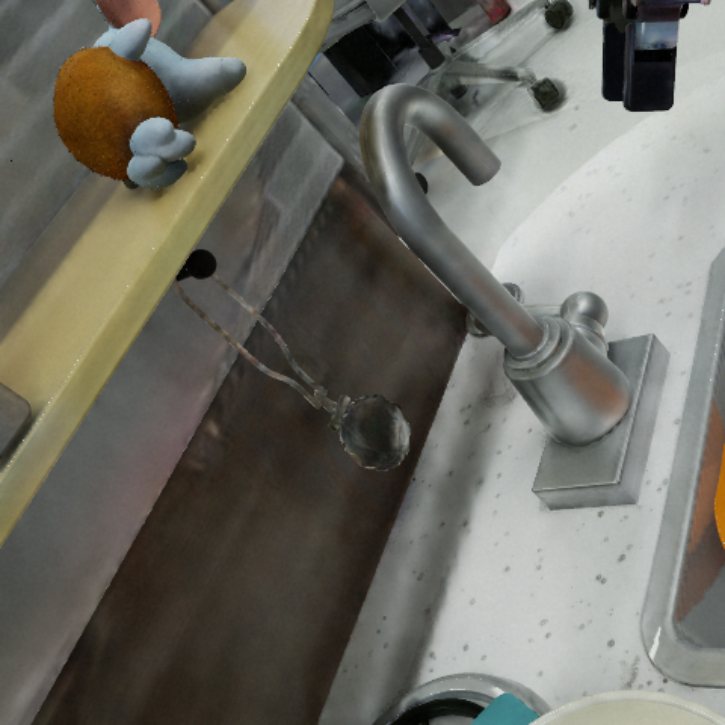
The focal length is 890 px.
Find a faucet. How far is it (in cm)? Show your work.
Pixel: (579, 382)
Edge pixels: (559, 510), (592, 327)
Span in the image = sqrt((592 - 559)^2 + (510 - 327)^2) = 186 px
Actual span ≈ 9.1 cm
Distance from the camera = focal length * actual span / span in the image = 890 * 9.1 / 186 = 43.5 cm
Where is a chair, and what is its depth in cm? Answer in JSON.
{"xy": [450, 71], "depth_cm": 223.2}
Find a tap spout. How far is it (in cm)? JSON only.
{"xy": [444, 120], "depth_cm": 41.2}
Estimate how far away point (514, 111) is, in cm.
217.5
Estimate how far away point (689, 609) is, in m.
0.370
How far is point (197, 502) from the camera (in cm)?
42.4
